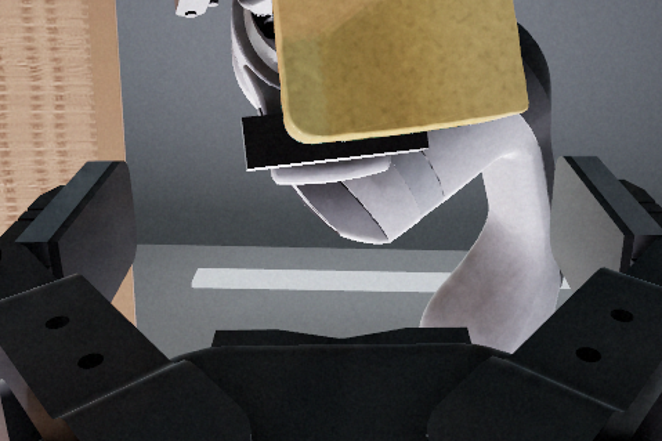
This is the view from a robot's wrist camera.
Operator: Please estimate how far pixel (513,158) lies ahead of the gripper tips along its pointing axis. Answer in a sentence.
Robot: Pixel (513,158) is 33.3 cm ahead.
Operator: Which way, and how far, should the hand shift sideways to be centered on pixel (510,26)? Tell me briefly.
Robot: Something like 4.9 cm right.
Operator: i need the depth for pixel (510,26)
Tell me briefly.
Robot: Depth: 21.4 cm.
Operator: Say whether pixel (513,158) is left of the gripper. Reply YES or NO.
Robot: NO
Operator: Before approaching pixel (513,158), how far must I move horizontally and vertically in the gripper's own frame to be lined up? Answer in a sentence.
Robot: It's 11.7 cm right and 12.3 cm down.
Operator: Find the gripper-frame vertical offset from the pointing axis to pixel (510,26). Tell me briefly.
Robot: About 2.1 cm up.
